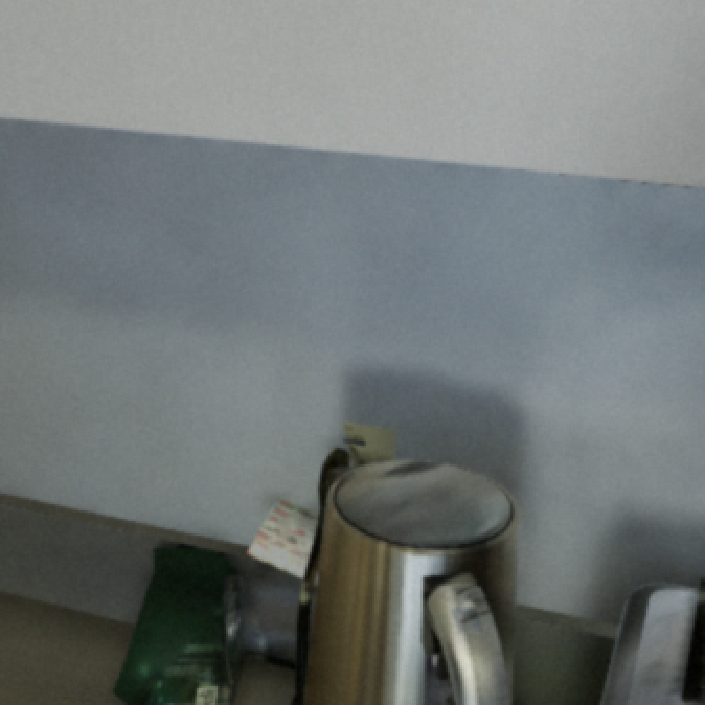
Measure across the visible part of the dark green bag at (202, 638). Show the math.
True size ≈ 9.6 cm
Edges: (136, 622), (244, 649)
Size in the image = √((244 - 136)² + (649 - 622)²) = 111 px
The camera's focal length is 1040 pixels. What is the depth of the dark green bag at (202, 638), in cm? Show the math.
Depth = focal length · true size / size in the image = 1040 · 9.6 / 111 = 89.9 cm
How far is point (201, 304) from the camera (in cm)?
81.6
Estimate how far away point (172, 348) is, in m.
0.842
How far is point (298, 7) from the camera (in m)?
0.352
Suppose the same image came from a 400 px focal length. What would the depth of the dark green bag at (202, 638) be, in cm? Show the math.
Depth = focal length · true size / size in the image = 400 · 9.6 / 111 = 34.6 cm
